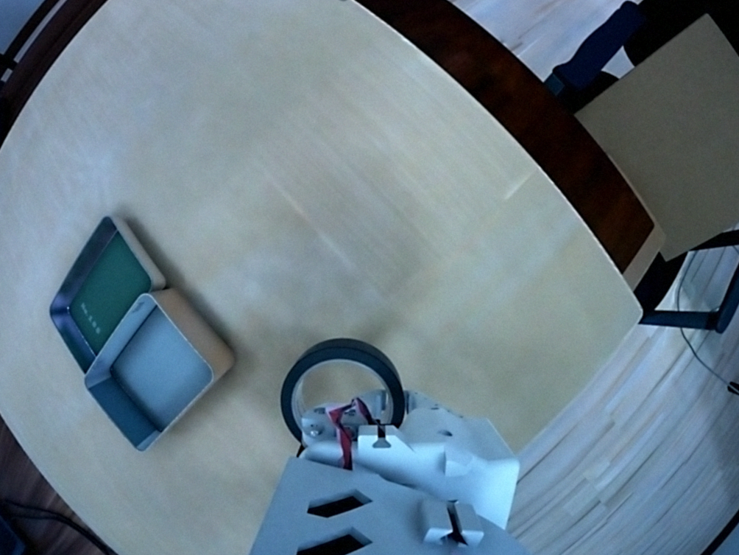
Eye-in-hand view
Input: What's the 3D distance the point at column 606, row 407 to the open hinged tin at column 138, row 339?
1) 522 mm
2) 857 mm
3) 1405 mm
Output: 3
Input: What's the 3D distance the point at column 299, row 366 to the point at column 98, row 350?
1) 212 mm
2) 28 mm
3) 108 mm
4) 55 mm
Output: 1
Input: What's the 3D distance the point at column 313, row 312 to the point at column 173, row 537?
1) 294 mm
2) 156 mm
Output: 1
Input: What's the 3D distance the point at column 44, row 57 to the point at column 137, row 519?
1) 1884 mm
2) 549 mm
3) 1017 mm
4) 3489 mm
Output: 2
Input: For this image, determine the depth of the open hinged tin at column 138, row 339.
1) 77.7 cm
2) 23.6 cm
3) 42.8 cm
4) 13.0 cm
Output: 2
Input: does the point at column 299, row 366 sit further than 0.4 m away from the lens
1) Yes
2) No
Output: 2
